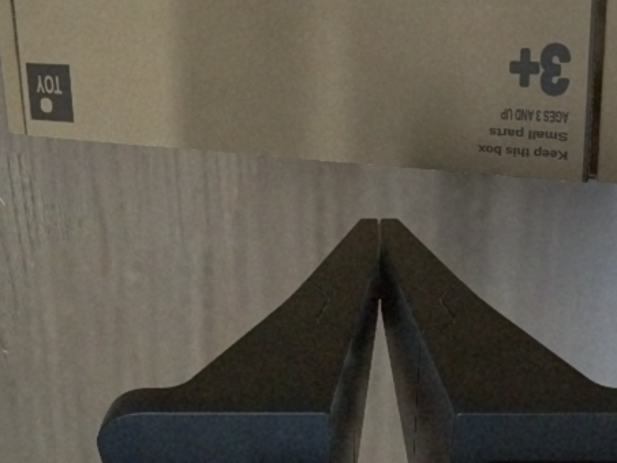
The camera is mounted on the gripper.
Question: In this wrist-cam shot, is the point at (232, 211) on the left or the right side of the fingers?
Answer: left

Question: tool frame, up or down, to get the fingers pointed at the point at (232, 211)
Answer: down

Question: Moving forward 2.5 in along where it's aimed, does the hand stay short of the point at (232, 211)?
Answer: yes

